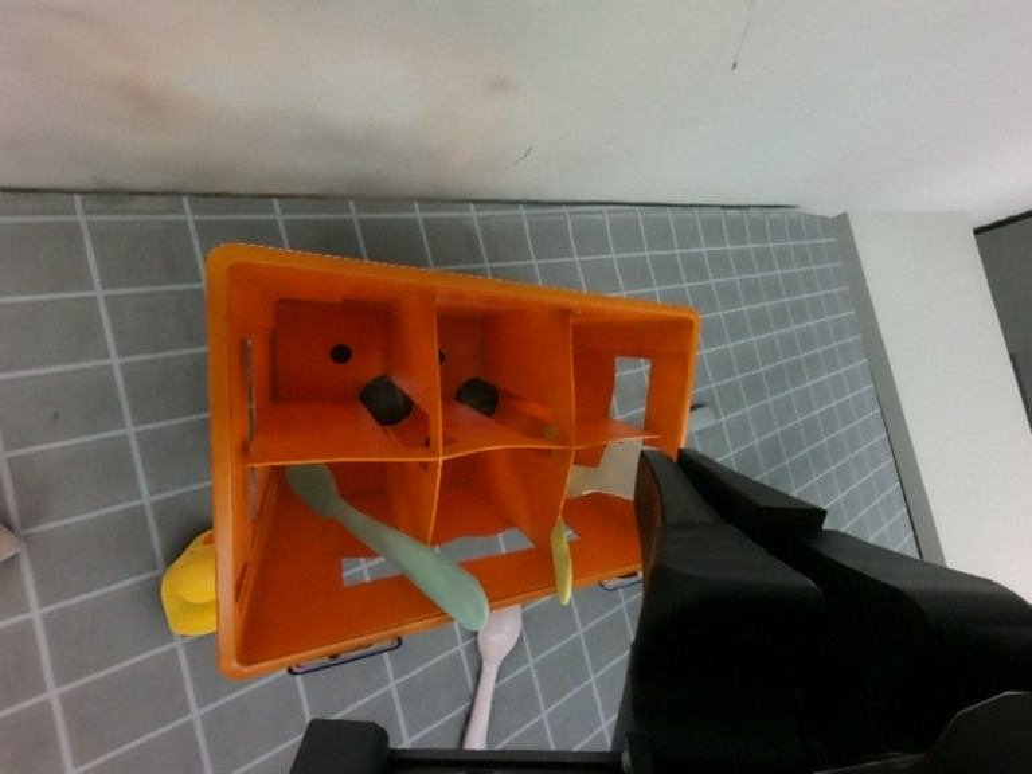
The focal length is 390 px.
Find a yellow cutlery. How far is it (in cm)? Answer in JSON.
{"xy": [559, 551], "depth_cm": 17.0}
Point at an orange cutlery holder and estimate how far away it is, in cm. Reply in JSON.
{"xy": [556, 371], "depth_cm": 18.7}
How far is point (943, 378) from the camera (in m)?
0.813
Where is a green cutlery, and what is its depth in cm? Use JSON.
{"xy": [324, 497], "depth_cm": 22.2}
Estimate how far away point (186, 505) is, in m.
0.217
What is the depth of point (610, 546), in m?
0.211
